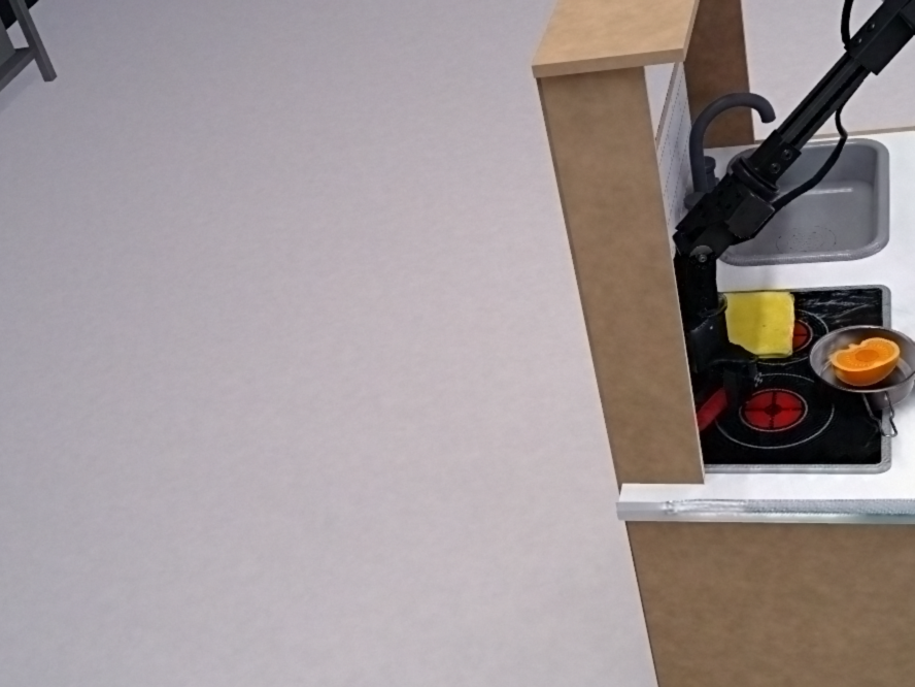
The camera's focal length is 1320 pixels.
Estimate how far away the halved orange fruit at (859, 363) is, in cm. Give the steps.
Physical size: about 5.9 cm
Edges: (833, 372), (899, 352)
Size in pixels = sqrt((899 - 833)^2 + (372 - 352)^2) = 69 px
Depth = focal length * physical size / size in pixels = 1320 * 5.9 / 69 = 112.9 cm
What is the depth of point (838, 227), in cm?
152.9
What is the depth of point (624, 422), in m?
1.16
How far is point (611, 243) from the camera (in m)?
1.05
